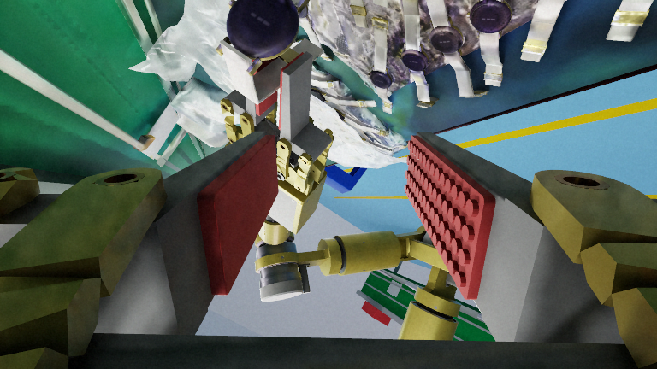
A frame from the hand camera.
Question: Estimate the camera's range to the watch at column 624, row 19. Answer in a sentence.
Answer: Relative to the camera, the watch at column 624, row 19 sits at a depth of 249 millimetres.

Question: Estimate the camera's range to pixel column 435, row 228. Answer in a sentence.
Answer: Relative to the camera, pixel column 435, row 228 sits at a depth of 78 millimetres.

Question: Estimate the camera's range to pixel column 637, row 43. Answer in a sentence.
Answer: Relative to the camera, pixel column 637, row 43 sits at a depth of 262 millimetres.

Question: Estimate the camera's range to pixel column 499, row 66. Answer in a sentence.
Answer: Relative to the camera, pixel column 499, row 66 sits at a depth of 352 millimetres.

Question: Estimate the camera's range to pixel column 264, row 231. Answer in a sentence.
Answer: Relative to the camera, pixel column 264, row 231 sits at a depth of 413 millimetres.

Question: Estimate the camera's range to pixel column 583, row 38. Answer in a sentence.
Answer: Relative to the camera, pixel column 583, row 38 sits at a depth of 281 millimetres.

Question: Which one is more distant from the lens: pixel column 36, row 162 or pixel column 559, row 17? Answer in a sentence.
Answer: Between pixel column 36, row 162 and pixel column 559, row 17, the object deeper in the scene is pixel column 36, row 162.

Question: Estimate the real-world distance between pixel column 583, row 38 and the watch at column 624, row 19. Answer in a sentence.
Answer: From pixel column 583, row 38 to the watch at column 624, row 19 it is 32 millimetres.

